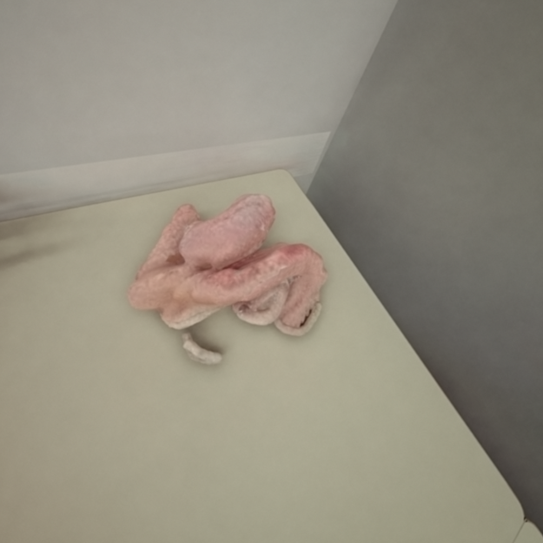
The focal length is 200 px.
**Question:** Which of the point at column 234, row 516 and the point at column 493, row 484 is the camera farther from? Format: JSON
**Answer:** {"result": "point at column 493, row 484"}

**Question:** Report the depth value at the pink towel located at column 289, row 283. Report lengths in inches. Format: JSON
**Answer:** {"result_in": 7.3}

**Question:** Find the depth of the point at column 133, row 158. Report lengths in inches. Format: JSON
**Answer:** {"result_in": 7.5}

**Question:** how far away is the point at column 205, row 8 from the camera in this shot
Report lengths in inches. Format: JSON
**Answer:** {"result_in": 5.3}

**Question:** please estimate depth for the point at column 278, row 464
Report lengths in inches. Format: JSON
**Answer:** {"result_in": 5.7}

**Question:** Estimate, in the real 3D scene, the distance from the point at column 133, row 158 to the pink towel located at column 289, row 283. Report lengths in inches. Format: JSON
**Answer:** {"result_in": 7.4}

